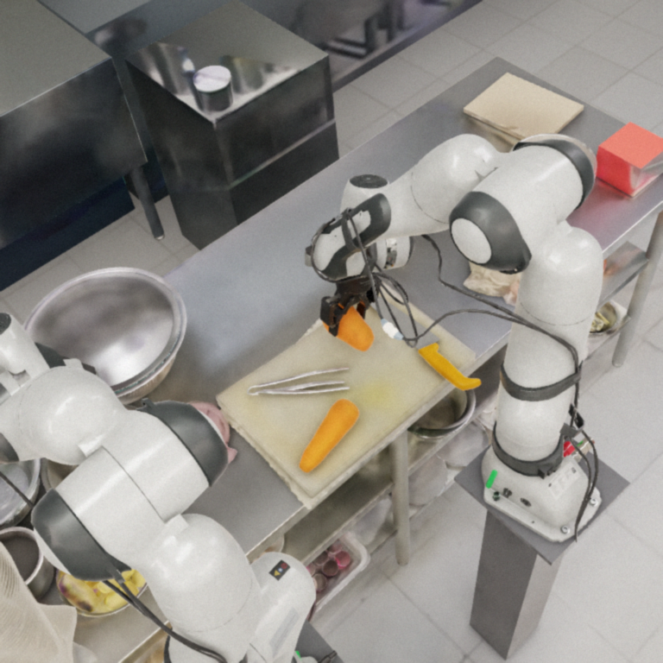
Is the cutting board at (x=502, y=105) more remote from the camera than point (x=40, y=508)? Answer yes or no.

yes

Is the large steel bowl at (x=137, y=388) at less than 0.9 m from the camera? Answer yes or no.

no

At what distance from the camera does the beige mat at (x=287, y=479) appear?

The beige mat at (x=287, y=479) is at a depth of 1.60 m.

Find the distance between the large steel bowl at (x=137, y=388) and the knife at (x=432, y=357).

The 3D distance between the large steel bowl at (x=137, y=388) and the knife at (x=432, y=357) comes to 0.60 m.

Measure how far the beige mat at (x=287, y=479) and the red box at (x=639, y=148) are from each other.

The estimated distance from the red box at (x=639, y=148) to the beige mat at (x=287, y=479) is 1.16 m.

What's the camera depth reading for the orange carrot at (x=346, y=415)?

Along the camera's viewing axis, the orange carrot at (x=346, y=415) is 1.57 m out.

